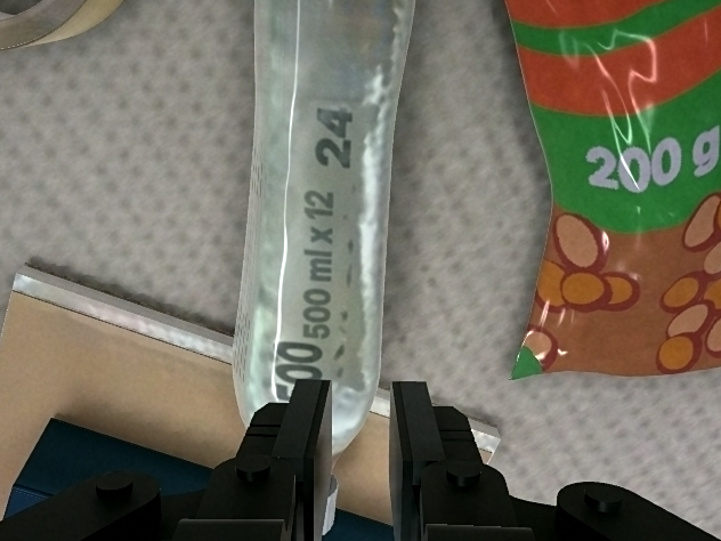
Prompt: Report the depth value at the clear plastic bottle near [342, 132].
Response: 25.3 cm

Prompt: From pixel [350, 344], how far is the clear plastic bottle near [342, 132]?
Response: 7.2 cm

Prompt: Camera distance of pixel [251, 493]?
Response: 10.8 cm

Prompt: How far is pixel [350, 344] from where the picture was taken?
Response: 27.3 cm

